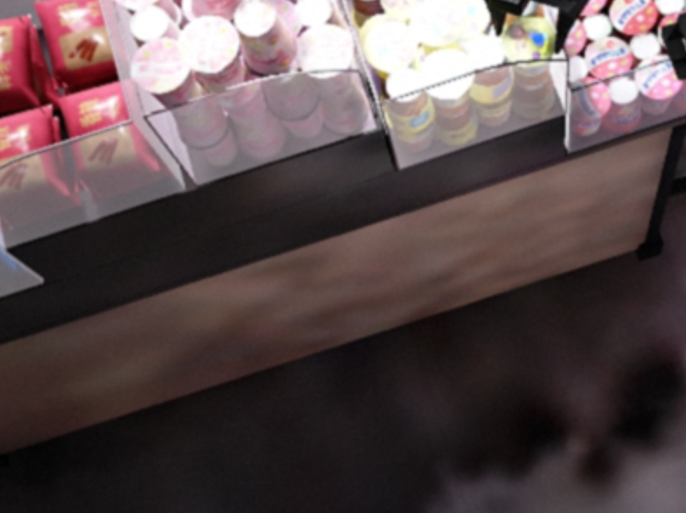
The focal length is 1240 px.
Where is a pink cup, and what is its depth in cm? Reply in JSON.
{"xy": [210, 46], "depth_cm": 136.6}
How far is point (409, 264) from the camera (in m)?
2.15
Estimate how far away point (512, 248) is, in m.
2.24
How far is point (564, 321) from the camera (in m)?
2.50
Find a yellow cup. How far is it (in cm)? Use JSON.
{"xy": [393, 42], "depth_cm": 160.1}
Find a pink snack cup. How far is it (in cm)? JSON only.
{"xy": [631, 9], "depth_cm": 183.3}
